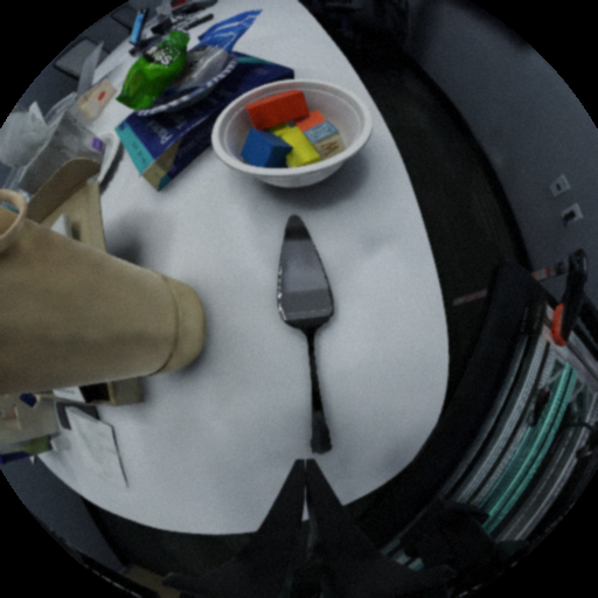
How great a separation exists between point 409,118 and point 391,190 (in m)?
1.50

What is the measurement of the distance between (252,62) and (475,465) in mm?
565

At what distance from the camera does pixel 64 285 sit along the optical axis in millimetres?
68

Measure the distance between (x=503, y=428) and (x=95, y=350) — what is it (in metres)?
0.32

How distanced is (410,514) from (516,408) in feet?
0.52

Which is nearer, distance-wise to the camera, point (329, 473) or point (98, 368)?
point (98, 368)

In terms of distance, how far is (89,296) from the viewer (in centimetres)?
8.4

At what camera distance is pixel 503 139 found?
742 millimetres

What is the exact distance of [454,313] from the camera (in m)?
0.92

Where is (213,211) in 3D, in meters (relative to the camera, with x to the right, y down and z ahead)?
(-0.093, -0.094, 0.234)

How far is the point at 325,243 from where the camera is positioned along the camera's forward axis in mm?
217

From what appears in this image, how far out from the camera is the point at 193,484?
0.631ft

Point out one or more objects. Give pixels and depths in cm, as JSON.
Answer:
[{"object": "green bag", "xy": [136, 92], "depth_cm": 16.9}, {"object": "metal cake server", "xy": [298, 272], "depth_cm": 20.5}, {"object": "white flat sheet", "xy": [97, 446], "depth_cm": 19.8}, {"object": "red block", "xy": [293, 105], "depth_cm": 18.7}]

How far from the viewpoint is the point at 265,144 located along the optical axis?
0.601 ft

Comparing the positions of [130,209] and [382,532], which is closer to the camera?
[382,532]

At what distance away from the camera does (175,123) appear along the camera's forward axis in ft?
0.68

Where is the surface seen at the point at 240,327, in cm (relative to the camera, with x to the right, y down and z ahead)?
(-5.4, 2.6, 21.3)

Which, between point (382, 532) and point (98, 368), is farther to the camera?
point (382, 532)
